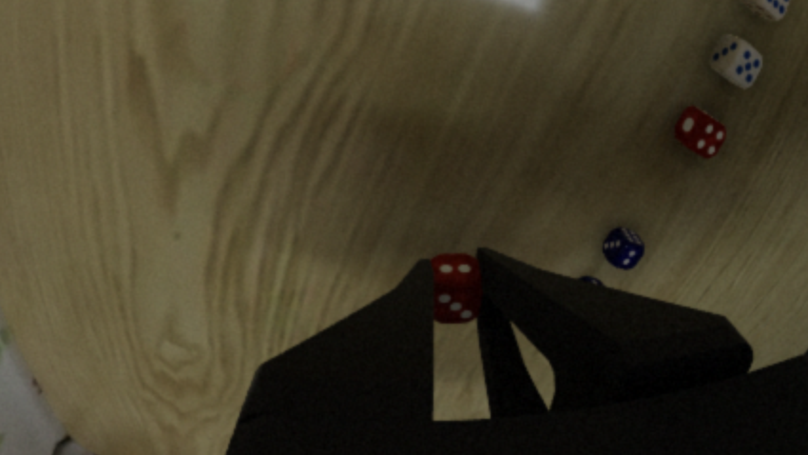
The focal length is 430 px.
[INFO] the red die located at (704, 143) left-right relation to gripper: right
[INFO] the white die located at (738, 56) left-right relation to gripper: right
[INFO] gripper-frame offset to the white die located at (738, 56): right: 96 mm; up: 65 mm; forward: 15 mm
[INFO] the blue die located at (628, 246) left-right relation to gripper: right
